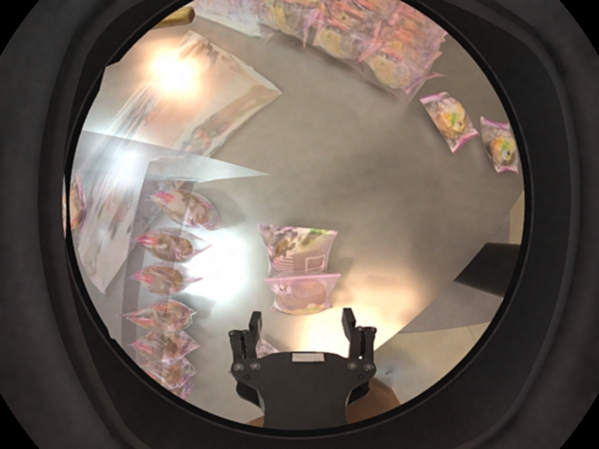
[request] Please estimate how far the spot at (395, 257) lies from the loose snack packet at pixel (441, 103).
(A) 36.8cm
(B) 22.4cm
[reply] B
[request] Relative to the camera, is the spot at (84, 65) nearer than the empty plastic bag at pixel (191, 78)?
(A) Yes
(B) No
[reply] A
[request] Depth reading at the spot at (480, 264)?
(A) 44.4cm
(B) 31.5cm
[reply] A
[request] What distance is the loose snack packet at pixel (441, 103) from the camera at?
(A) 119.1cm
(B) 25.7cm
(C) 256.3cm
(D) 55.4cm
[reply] B
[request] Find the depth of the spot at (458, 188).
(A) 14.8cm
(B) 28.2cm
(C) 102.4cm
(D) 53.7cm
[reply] B
